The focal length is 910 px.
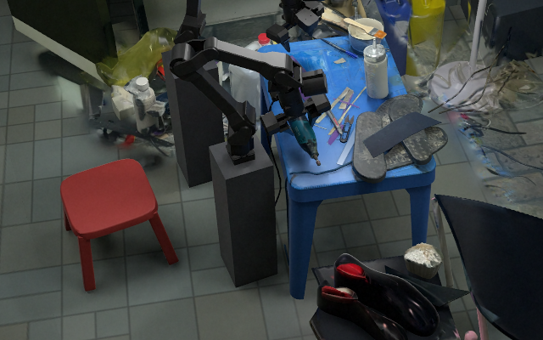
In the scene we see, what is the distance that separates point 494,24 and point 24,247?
184.5 cm

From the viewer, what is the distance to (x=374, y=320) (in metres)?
2.27

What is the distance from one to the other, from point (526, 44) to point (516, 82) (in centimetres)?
20.5

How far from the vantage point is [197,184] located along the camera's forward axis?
3.11m

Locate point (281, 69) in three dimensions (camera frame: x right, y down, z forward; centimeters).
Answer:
(2.4, -25.0, 226.3)

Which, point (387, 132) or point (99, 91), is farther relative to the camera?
point (99, 91)

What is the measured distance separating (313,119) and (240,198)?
1.013 feet

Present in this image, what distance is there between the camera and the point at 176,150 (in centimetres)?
315.2

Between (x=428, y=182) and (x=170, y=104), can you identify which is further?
(x=170, y=104)

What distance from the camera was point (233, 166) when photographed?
2.50m

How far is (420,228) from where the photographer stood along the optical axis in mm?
2623

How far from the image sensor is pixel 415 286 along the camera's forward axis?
2.38m

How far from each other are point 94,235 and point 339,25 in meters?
1.10

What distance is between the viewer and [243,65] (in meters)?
2.27

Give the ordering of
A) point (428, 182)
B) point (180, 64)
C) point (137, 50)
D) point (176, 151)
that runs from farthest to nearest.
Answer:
point (137, 50) → point (176, 151) → point (428, 182) → point (180, 64)

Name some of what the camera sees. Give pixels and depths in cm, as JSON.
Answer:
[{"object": "black shoe", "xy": [370, 322], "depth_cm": 228.0}, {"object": "paintbrush", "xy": [371, 30], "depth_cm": 278.3}, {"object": "white squeeze bottle", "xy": [378, 79], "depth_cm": 261.5}, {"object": "dark grey shoe sole", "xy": [422, 147], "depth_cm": 248.5}, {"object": "low red stool", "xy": [109, 211], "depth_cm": 272.2}, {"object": "dark rectangular sheet", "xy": [416, 125], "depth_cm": 254.3}]

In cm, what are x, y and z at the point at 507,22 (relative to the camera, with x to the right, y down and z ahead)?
(87.4, -54.4, 336.5)

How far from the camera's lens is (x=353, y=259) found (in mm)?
2393
